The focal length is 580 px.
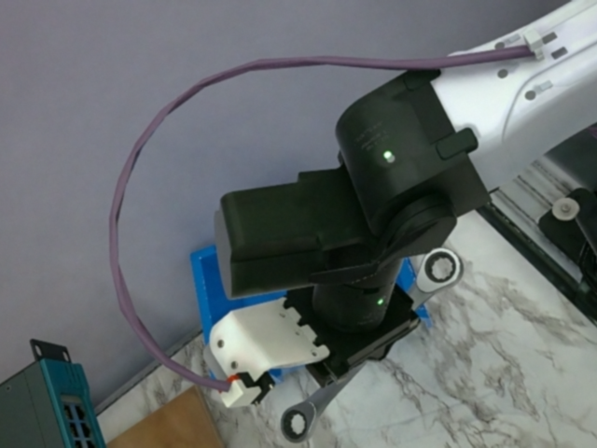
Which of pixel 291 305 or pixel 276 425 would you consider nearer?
pixel 291 305

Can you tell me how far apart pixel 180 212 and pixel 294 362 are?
0.954 feet

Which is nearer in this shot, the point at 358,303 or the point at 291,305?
the point at 358,303

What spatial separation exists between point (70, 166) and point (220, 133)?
0.148m

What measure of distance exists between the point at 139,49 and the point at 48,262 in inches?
9.54

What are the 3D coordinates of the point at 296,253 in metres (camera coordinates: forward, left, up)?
(0.344, 0.001, -0.018)

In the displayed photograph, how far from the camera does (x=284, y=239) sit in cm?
32.5

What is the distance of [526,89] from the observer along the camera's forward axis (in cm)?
27.5

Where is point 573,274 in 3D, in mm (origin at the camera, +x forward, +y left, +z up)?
(652, -315, -58)

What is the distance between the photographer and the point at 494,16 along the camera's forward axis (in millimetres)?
719

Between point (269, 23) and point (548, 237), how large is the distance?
0.398m

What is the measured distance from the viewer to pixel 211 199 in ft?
2.125

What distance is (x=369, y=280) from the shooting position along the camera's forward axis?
1.239 feet

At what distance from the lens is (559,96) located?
271 mm

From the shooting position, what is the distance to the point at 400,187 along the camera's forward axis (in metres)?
0.288

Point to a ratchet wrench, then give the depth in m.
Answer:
[312,409], 0.535 m

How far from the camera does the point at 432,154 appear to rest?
0.937 ft

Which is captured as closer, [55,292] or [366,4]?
[366,4]
